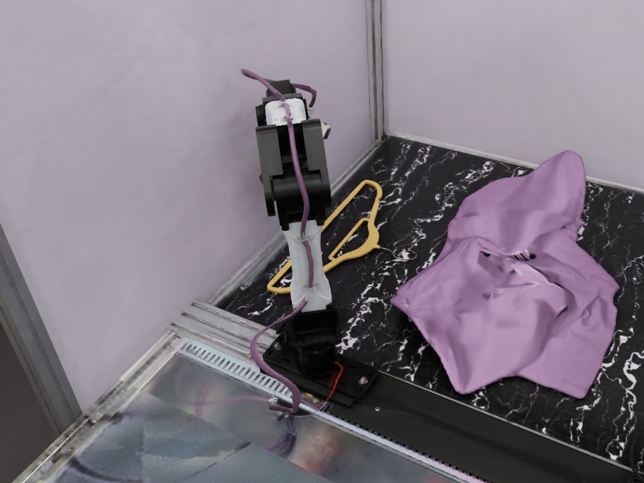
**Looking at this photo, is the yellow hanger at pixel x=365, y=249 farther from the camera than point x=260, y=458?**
Yes.

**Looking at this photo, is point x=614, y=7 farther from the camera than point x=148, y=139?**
Yes.

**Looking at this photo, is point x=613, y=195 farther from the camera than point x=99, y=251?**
Yes.

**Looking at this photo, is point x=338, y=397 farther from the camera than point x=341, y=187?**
No.

